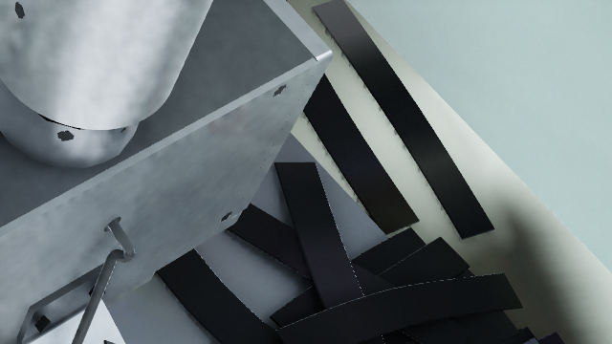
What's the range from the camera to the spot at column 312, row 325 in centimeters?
58.4 cm

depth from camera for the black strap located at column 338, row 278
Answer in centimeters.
60.4 cm

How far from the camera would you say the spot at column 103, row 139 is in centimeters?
37.5 cm

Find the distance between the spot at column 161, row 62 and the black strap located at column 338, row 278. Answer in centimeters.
26.4 cm

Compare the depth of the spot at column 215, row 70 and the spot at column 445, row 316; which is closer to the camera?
the spot at column 215, row 70

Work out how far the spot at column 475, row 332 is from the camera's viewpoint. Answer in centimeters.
61.0 cm

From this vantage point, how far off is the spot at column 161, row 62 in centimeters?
35.0 cm

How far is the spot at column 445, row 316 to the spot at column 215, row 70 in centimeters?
22.0 cm

